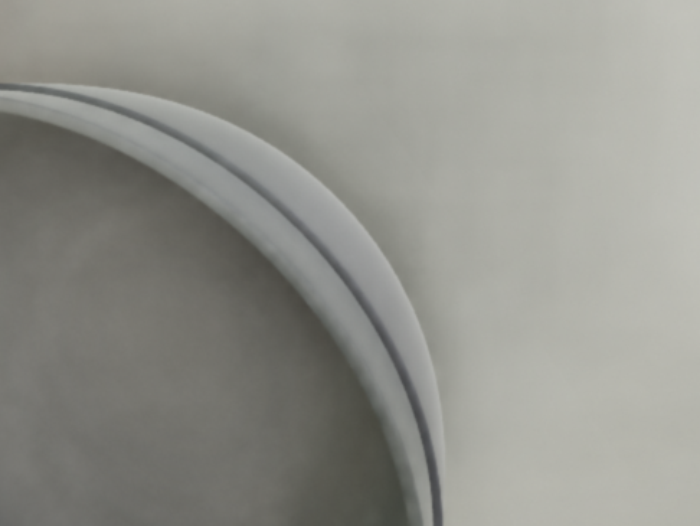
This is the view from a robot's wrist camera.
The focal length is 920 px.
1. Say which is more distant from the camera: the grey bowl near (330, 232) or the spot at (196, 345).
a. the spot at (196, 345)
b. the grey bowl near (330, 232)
a. the spot at (196, 345)
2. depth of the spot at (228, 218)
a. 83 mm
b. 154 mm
b. 154 mm
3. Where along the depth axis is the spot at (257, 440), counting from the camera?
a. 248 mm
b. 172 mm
a. 248 mm
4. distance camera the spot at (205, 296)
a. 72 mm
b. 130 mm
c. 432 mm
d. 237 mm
d. 237 mm
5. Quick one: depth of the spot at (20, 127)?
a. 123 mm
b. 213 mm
b. 213 mm
